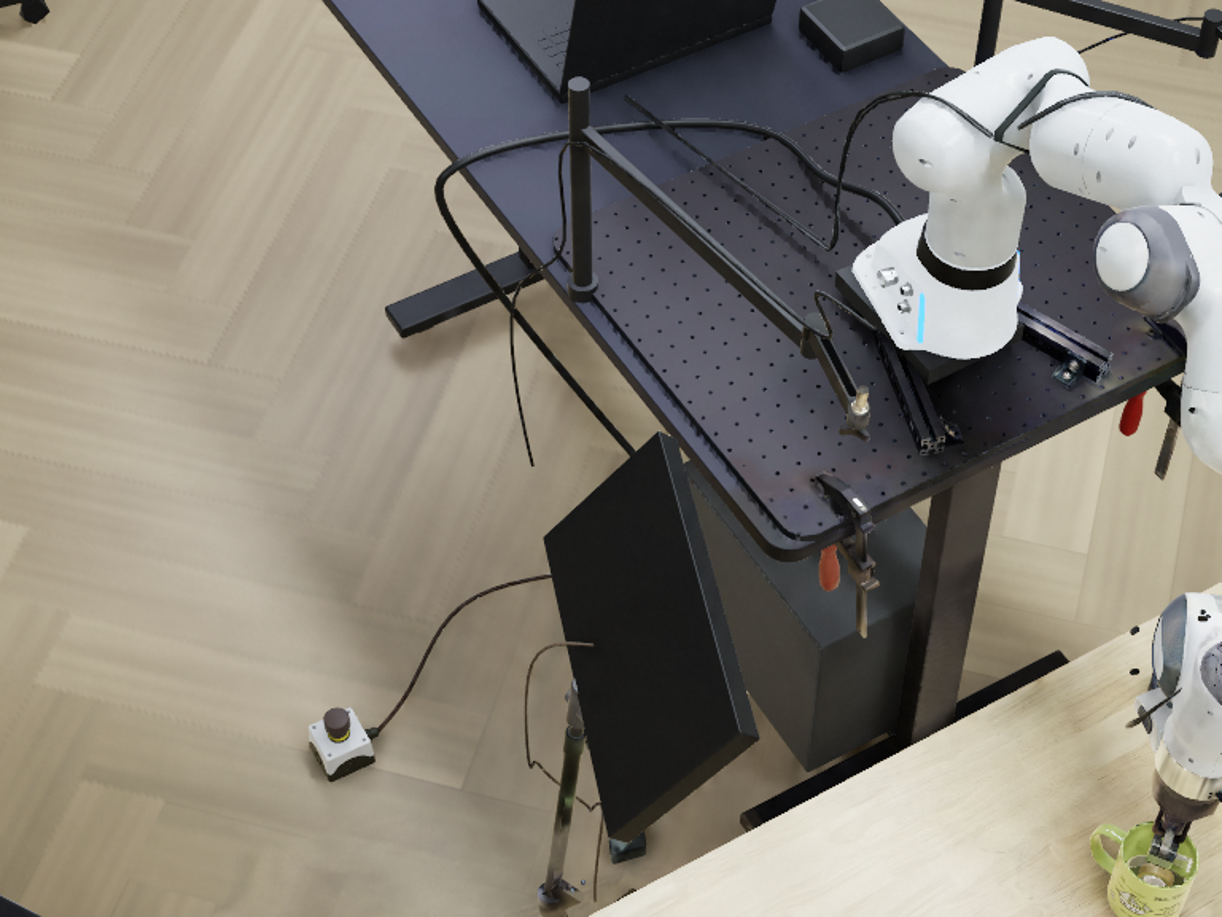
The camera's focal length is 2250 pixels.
Is the breadth of the stop button located at (341, 737) smaller than 0.6 feet?
yep

How far is the stop button located at (341, 737) from me, looking through this camera?
about 11.2 feet

What's the depth of the small computer in this frame?
about 10.4 feet

